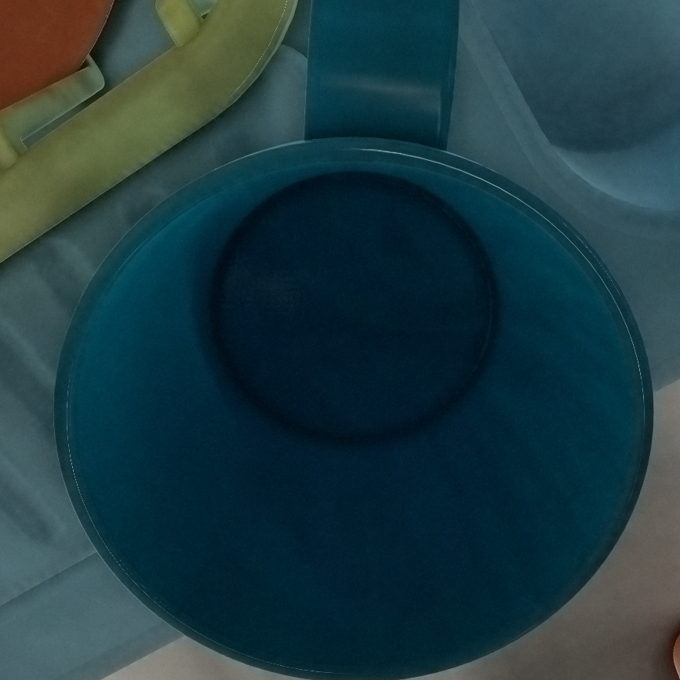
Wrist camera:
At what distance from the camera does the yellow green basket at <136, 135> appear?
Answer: Approximately 10.6 centimeters
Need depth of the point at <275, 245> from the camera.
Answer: Approximately 11.3 centimeters
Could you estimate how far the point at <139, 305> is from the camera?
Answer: Approximately 9.1 centimeters
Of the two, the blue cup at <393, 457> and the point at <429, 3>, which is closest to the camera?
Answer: The point at <429, 3>
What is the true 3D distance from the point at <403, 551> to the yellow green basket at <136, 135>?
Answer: Approximately 6.4 centimeters
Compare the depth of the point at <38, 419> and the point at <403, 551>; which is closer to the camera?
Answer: The point at <403, 551>
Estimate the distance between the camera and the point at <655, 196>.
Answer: Approximately 12.6 centimeters
